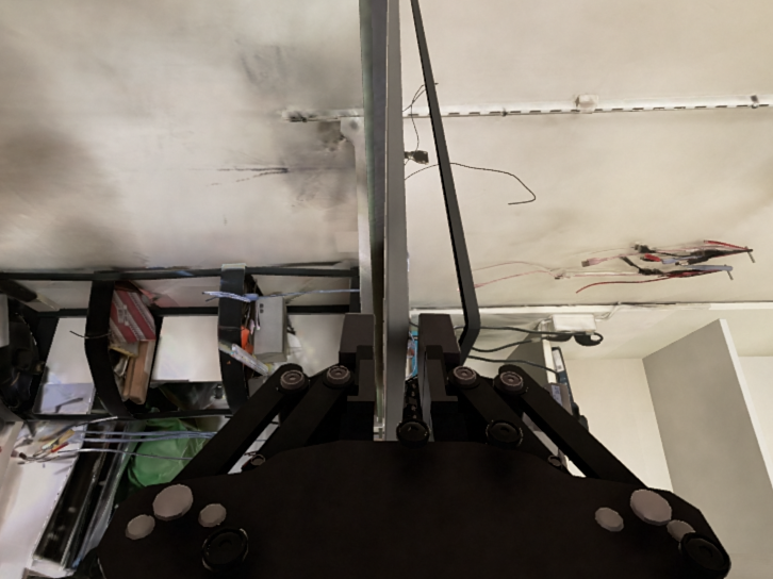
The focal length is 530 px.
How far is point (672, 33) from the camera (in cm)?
56.5
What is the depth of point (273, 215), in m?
0.91
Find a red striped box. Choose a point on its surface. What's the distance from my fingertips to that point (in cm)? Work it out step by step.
Where the fingertips would meet: pixel (395, 331), depth ≈ 14.8 cm
Red striped box: pixel (121, 328), depth ≈ 109.1 cm
Forward = object depth - fingertip depth = 109.1 - 14.8 = 94.3 cm
Right of the fingertips ≈ -53.6 cm
Down from the fingertips ≈ 20.2 cm
Distance = √(forward² + right² + down²) = √(94.3² + (-53.6)² + 20.2²) = 110.3 cm
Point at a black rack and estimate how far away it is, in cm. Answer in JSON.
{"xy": [40, 328], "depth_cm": 129.5}
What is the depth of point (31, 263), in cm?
107.4
